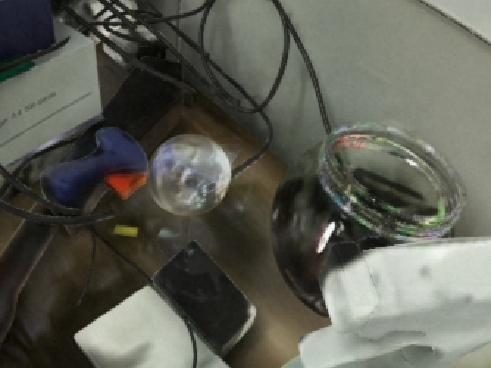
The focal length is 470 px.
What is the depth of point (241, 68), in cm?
59.6
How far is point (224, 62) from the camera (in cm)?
62.3
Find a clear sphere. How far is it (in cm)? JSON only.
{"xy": [177, 170], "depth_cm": 35.2}
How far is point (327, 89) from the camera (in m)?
0.486
